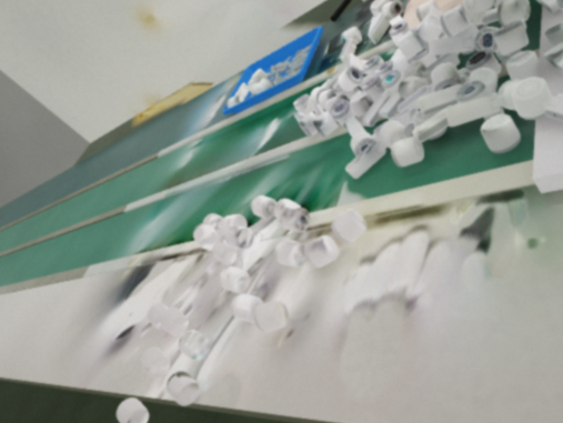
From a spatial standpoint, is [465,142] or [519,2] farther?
[519,2]

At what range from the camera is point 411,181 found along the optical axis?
3.328 feet

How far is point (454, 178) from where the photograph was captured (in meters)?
0.94

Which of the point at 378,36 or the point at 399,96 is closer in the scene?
the point at 399,96

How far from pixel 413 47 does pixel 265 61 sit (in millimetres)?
973

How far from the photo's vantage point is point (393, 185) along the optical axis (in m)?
1.04

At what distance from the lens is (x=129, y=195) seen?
7.262 ft

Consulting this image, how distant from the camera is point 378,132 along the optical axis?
3.721 ft

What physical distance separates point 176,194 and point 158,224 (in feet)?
0.48

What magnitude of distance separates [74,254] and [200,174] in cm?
82.7

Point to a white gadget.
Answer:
(353, 76)

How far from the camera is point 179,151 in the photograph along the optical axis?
214.9 cm

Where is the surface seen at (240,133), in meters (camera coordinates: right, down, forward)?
(-0.159, -0.300, 1.810)

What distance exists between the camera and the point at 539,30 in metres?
1.05

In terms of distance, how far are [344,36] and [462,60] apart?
1.773 feet

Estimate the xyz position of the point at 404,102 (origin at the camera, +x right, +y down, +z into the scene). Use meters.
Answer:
(0.299, -0.264, 1.138)

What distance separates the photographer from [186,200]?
1745mm

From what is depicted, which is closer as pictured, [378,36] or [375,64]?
[375,64]
